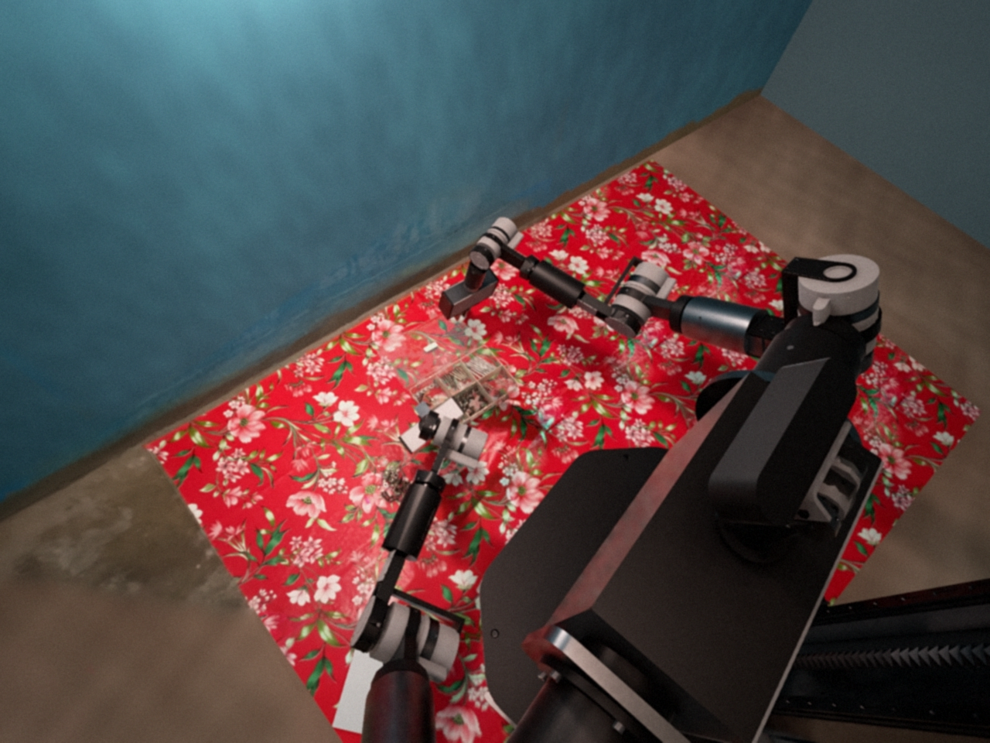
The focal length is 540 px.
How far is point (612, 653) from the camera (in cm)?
52.4
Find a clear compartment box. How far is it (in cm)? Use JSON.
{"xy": [421, 349], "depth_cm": 141.6}
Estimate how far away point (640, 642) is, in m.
0.469
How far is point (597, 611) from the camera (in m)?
0.478
